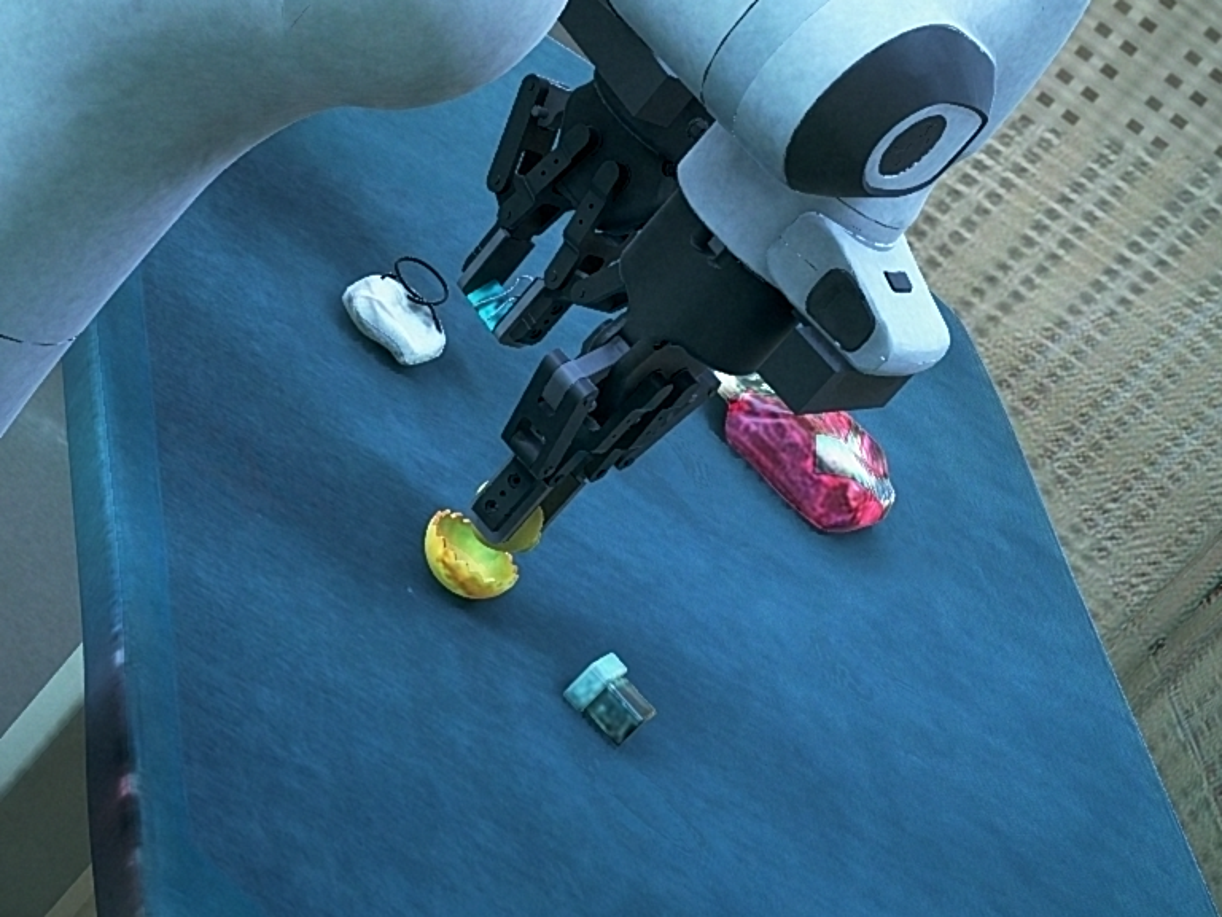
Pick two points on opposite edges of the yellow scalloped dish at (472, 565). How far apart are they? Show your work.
Real span ≈ 4.2 cm
Edge pixels: (428, 528), (503, 592)
Span in the image = √((503 - 428)² + (592 - 528)²) = 99 px
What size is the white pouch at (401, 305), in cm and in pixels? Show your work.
Real span ≈ 4.6 cm
Edge pixels: (383, 273), (431, 358)
Span in the image = √((431 - 383)² + (358 - 273)²) = 98 px
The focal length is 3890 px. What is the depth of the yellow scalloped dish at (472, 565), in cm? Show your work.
Depth = focal length · real span / span in the image = 3890 · 4.2 / 99 = 165.0 cm
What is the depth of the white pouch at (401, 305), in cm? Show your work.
Depth = focal length · real span / span in the image = 3890 · 4.6 / 98 = 182.6 cm
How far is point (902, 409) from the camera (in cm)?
225.6
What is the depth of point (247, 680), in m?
1.505
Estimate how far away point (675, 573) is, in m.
1.859
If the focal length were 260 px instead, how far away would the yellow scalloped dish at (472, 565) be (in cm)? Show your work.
Depth = focal length · real span / span in the image = 260 · 4.2 / 99 = 11.0 cm
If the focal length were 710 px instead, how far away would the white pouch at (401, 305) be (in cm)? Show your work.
Depth = focal length · real span / span in the image = 710 · 4.6 / 98 = 33.3 cm
